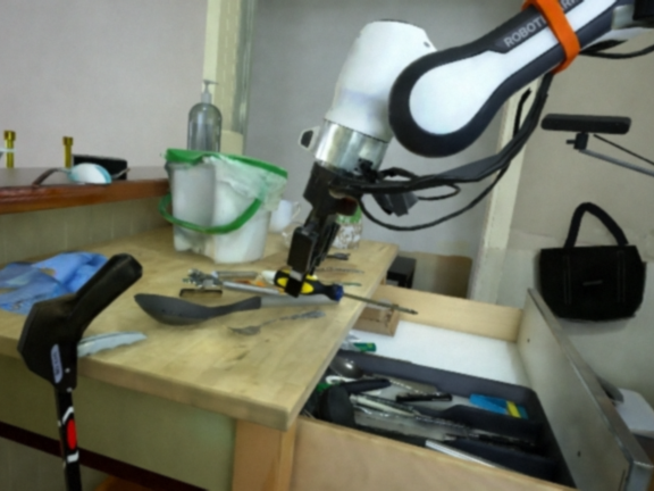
> If you measured from the camera, would the black stick @ (57, 344) or the white bucket @ (227, 200) be closer?
the black stick
> How far from the camera would you say point (65, 425) is?
roughly 0.542 m
> Work out how far point (90, 174) is from the camera's viewpoint.
roughly 0.873 m
> Compute the depth of point (76, 300) in camera coordinates.
roughly 0.518 m
> Quick one: depth of point (623, 450)?
roughly 0.576 m
